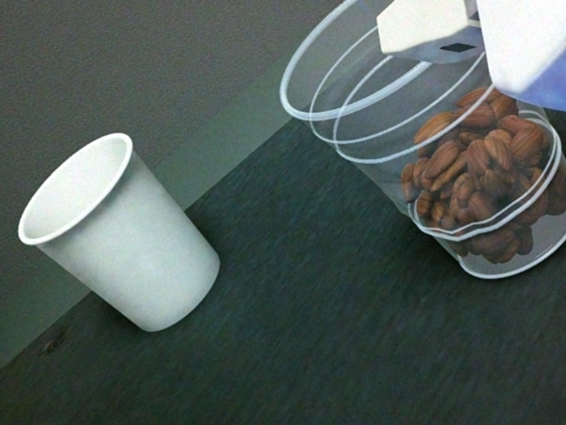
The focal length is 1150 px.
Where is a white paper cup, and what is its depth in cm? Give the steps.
Pixel: (149, 256)
Edge pixels: (56, 169), (194, 307)
Apparent size = sqrt((194 - 56)^2 + (307 - 169)^2) = 195 px
True size: about 11.7 cm
Depth = focal length * true size / apparent size = 1150 * 11.7 / 195 = 69.0 cm
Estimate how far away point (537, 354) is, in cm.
46.5
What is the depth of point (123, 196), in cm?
61.9
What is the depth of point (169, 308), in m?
0.654
